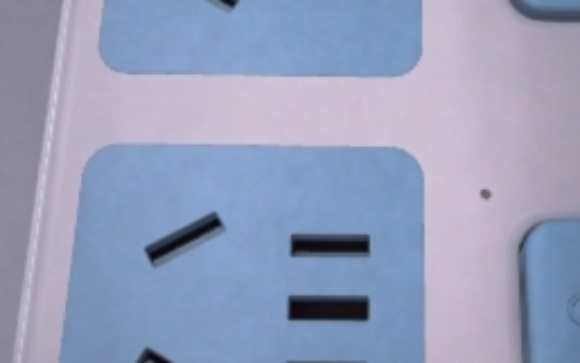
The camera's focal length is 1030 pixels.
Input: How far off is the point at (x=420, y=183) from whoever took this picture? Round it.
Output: Approx. 10 cm.
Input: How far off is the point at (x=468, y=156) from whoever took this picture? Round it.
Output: Approx. 10 cm.
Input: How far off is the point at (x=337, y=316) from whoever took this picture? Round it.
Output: Approx. 10 cm.
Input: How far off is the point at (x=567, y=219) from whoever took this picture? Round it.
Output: Approx. 10 cm.
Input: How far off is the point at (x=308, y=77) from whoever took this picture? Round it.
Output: Approx. 11 cm.
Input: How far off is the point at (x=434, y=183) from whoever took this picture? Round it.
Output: Approx. 10 cm.
